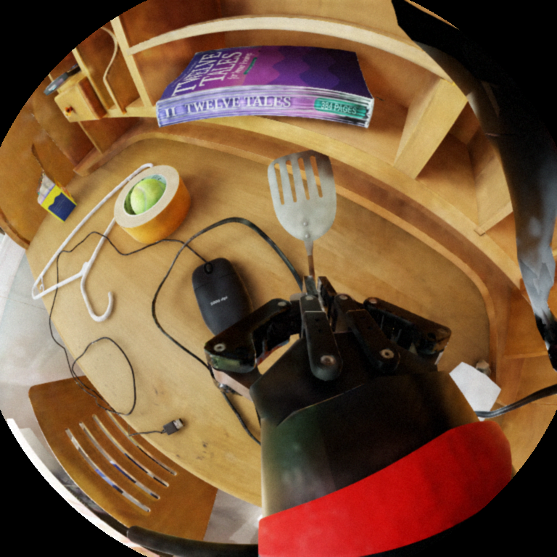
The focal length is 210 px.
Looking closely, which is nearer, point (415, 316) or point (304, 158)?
point (415, 316)

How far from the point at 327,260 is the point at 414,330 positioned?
0.180 metres

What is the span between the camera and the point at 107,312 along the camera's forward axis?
238 mm

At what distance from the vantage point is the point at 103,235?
0.274 metres

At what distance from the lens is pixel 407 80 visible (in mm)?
123

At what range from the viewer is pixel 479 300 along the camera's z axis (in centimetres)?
24.9

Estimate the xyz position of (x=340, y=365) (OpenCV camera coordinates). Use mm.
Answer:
(22, 31, 70)

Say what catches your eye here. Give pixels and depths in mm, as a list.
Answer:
- orange handled spatula (308, 219): 186 mm
- yellow crayon box (59, 201): 265 mm
- small drawer (101, 115): 176 mm
- wooden chair (186, 500): 211 mm
- black power cord (252, 226): 251 mm
- purple book (287, 93): 106 mm

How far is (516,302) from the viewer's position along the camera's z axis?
0.212 metres

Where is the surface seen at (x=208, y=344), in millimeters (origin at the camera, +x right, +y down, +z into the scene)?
(-31, 29, 87)

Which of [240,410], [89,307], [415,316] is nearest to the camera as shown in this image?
[415,316]

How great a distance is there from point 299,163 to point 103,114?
340 millimetres

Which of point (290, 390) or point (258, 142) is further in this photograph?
point (258, 142)

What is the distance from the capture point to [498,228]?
10.5 cm

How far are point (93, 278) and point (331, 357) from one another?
1.251ft

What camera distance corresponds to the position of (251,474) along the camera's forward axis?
18.4 centimetres

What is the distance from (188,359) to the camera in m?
0.230

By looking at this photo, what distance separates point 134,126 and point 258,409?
2.166ft
